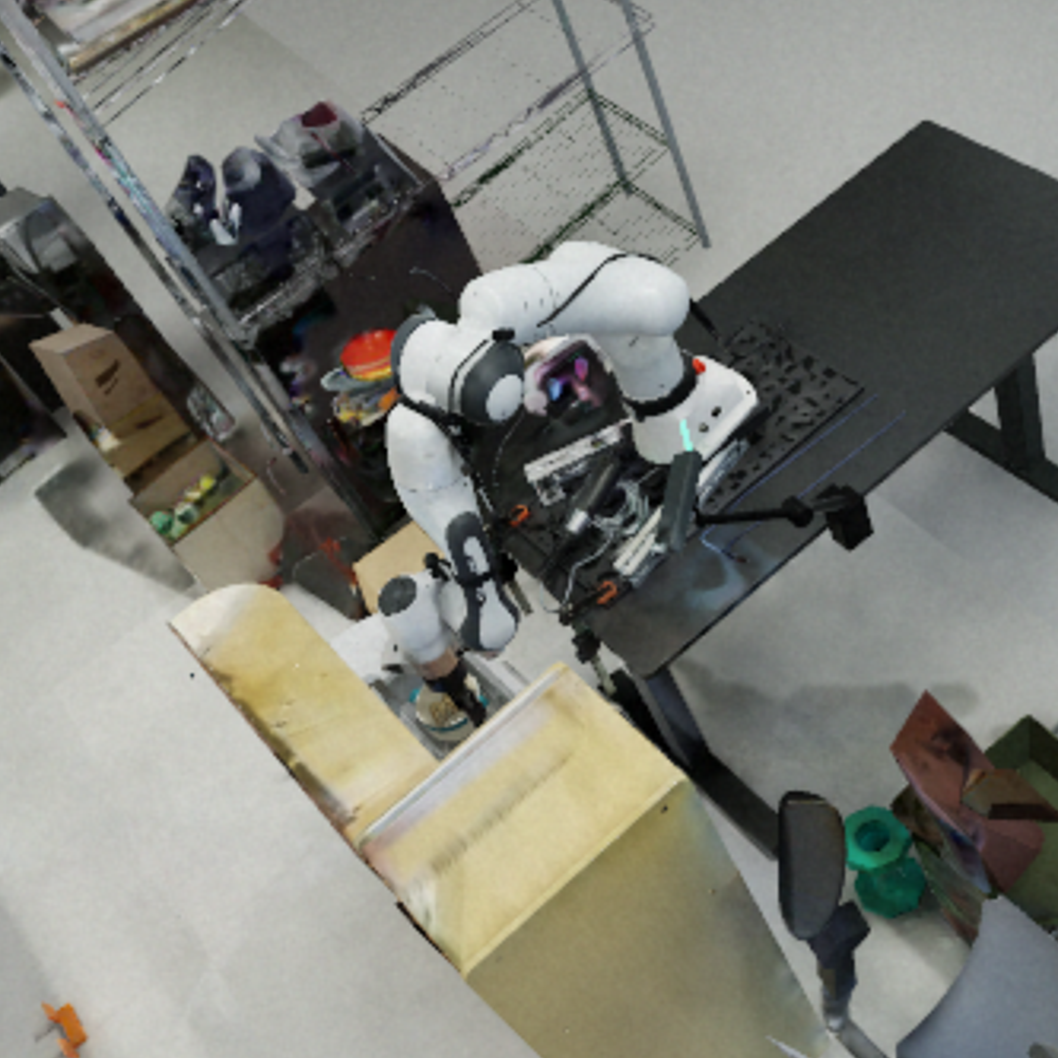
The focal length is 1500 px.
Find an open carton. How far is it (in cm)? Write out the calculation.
Position in the image: (246, 522)
Opposite edges: (178, 557), (264, 486)
Size in the image = √((264 - 178)² + (557 - 486)²) = 112 px
Physical size ≈ 26.8 cm
Distance from the camera = focal length · physical size / size in the image = 1500 · 26.8 / 112 = 358.9 cm
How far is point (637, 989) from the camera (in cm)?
217.1
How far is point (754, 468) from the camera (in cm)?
255.3
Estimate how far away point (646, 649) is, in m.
2.409
